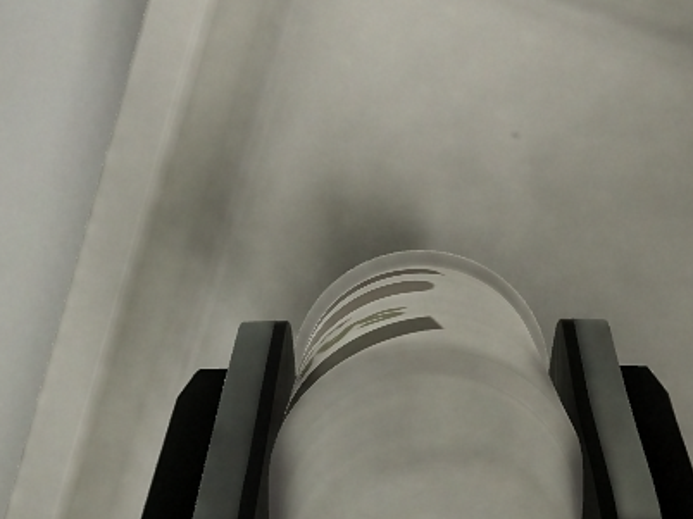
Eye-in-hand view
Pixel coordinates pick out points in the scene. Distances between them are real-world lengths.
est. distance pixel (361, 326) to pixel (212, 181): 7.1 centimetres
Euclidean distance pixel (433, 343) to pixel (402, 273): 3.9 centimetres
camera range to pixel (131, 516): 20.2 centimetres
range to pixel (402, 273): 14.4 centimetres
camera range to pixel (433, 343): 10.7 centimetres
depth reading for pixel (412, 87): 18.0 centimetres
